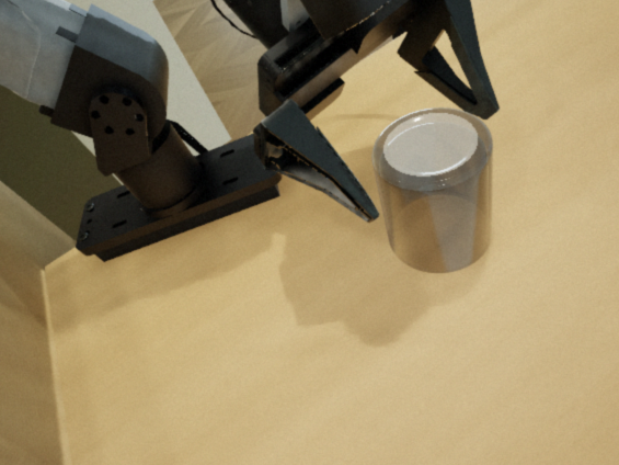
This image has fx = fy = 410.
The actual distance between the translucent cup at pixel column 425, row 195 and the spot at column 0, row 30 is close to 263 millimetres.
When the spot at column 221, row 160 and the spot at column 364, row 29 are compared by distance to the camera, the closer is the spot at column 364, row 29.
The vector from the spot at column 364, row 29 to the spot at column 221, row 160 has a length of 207 millimetres.
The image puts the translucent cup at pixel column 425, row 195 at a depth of 224 millimetres.
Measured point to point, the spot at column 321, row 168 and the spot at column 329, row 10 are 75 millimetres apart.
